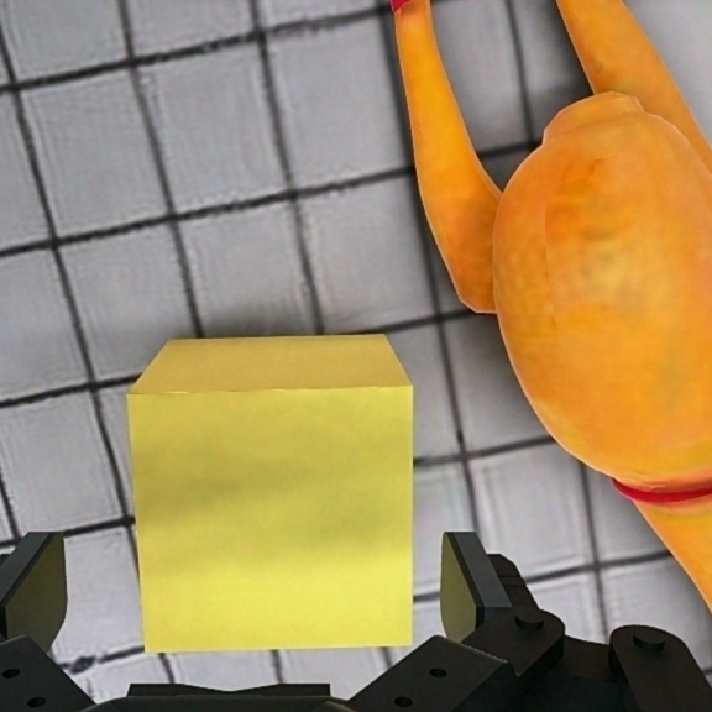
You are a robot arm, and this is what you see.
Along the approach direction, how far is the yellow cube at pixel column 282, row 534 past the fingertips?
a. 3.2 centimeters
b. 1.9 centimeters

b.

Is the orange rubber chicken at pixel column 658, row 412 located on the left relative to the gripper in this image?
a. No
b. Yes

a.

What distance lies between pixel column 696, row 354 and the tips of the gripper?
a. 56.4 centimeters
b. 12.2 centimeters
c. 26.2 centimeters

b.

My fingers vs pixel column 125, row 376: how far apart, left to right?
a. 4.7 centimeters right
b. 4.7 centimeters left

b.

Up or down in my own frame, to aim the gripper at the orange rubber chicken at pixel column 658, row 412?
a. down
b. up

b.

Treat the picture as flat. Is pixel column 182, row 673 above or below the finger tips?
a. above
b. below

b.

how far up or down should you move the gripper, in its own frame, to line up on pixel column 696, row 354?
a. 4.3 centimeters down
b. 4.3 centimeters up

b.

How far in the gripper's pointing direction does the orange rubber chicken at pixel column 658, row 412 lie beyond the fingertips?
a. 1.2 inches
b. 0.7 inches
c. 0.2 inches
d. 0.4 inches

a.

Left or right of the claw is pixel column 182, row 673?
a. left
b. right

a.

